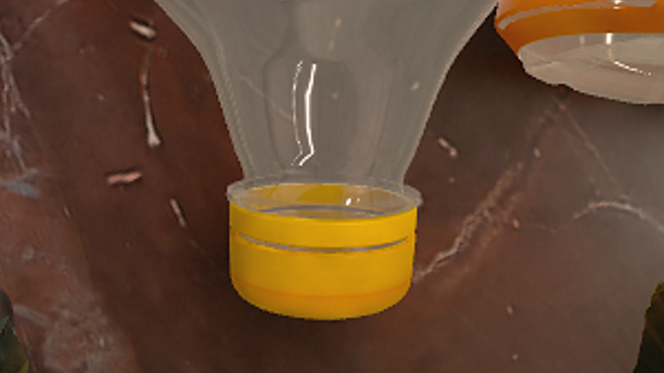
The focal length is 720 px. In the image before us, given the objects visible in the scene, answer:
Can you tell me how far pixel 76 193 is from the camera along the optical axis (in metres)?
0.136

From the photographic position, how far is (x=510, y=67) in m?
0.139

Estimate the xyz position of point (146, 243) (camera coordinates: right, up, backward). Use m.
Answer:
(-0.035, -0.011, -0.138)

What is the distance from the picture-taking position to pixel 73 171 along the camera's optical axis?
0.446 feet

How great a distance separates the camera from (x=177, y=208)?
0.452 ft

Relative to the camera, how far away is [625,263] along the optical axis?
0.144m

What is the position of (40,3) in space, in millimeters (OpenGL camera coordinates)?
(-55, 35, -133)

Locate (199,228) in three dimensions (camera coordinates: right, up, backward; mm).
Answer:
(-25, -8, -138)

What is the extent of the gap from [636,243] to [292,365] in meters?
0.070

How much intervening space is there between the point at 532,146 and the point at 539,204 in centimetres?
1.1

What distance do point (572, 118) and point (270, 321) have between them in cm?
7.0

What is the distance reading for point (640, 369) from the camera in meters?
0.079

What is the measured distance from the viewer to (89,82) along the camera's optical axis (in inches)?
5.29

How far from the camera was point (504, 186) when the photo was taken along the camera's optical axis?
0.141 metres

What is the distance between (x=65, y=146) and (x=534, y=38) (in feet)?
0.285

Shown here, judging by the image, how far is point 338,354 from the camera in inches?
5.59
